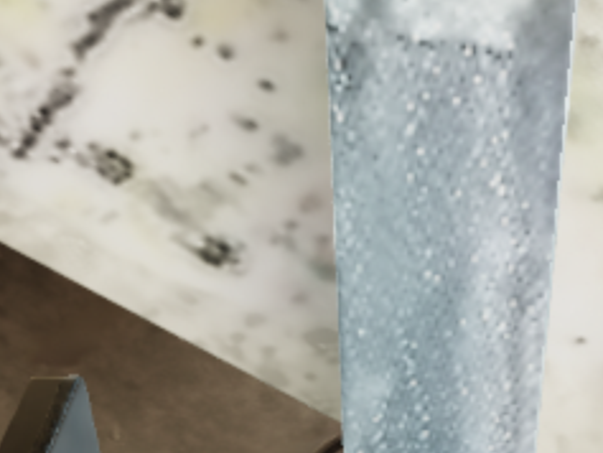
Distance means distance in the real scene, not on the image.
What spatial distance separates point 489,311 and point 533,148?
1.80 inches

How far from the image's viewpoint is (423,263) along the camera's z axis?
254 mm

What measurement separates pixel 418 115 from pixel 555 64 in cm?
3.2

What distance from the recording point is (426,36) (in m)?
0.225

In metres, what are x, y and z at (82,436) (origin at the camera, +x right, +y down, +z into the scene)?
(-0.029, 0.028, 0.144)

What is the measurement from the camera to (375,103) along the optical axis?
0.766ft

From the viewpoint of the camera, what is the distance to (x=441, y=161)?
0.239 meters

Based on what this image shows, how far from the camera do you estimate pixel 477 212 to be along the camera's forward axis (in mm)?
245

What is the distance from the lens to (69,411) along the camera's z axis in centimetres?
13.9

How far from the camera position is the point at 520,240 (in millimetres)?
248

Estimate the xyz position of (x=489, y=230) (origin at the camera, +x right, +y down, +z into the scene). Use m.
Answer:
(0.044, 0.001, 0.248)

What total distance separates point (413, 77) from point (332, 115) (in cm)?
2.0

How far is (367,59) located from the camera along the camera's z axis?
0.228 m

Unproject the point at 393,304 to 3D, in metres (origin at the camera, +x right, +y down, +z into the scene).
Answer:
(0.023, 0.019, 0.261)

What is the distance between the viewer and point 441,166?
0.240 meters

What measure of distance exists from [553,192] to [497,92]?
28 millimetres
